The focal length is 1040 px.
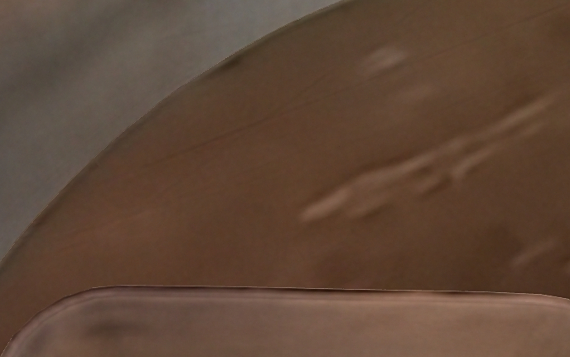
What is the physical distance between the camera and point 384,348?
0.630ft

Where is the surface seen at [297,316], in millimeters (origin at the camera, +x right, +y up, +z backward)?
(2, -24, -182)

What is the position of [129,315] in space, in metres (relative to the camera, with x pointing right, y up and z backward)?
(-0.027, -0.024, -0.180)

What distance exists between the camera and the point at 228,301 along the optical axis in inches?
7.00

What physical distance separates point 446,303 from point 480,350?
19 millimetres

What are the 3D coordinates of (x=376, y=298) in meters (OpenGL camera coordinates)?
(0.016, -0.021, -0.179)

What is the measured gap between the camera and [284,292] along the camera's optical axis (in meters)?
0.18

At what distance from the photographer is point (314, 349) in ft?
0.63

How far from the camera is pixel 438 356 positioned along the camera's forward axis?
0.640 ft

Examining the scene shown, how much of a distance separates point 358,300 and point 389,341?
0.052 ft

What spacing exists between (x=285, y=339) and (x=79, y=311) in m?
0.04

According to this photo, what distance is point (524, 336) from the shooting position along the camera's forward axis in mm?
190

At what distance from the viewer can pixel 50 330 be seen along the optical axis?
6.87 inches

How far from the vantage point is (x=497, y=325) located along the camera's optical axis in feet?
0.61

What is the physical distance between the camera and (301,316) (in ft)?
0.60
